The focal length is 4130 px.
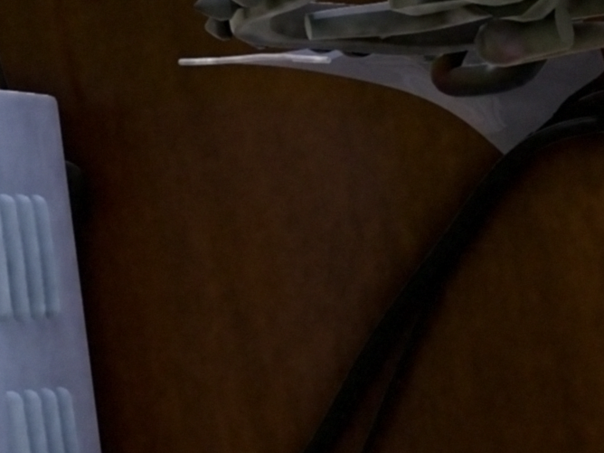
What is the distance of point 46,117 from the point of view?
1.149 meters

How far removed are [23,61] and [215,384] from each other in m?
0.112

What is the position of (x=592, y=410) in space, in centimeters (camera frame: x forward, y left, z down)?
(111.5, -7.8, 5.0)

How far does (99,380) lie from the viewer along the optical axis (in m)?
1.182

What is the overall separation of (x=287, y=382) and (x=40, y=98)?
0.106 metres

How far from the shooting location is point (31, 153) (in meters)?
1.134

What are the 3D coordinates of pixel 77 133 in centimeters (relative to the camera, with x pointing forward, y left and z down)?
(118.5, 6.5, -2.7)

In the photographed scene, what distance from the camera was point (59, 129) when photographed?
1.158m

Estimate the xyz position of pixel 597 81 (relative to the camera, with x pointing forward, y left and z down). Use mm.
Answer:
(1110, -79, -39)

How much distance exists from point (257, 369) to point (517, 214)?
9.1cm

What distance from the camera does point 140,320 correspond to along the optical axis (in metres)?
1.176

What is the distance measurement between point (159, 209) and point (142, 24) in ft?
0.174

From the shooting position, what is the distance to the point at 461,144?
1.132 metres

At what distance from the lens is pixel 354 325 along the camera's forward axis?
3.761 feet

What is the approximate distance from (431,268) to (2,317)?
120mm

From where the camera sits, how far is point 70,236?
115.5 centimetres

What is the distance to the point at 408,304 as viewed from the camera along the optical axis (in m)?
1.134
